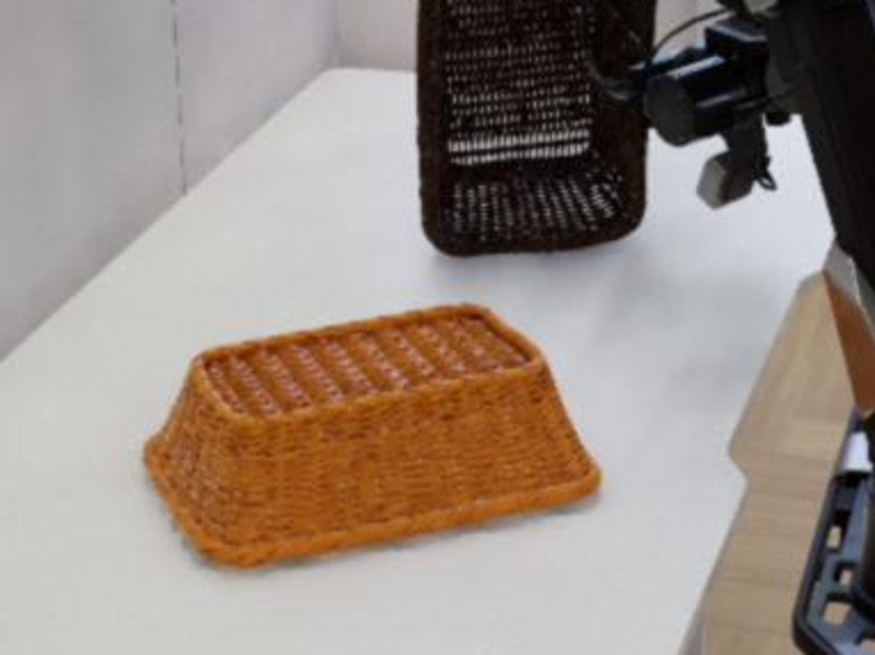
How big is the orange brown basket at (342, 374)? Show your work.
Real size ≈ 29.4 cm
Opposite edges: (148, 474), (558, 392)
Size in pixels = √((558 - 148)² + (474 - 392)²) = 418 px
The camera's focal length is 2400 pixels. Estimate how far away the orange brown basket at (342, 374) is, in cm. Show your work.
Depth = focal length × real size / size in pixels = 2400 × 29.4 / 418 = 168.8 cm
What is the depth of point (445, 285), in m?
2.013
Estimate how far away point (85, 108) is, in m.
2.017
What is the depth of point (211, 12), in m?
2.248
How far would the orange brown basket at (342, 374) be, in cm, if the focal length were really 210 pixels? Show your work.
Depth = focal length × real size / size in pixels = 210 × 29.4 / 418 = 14.8 cm
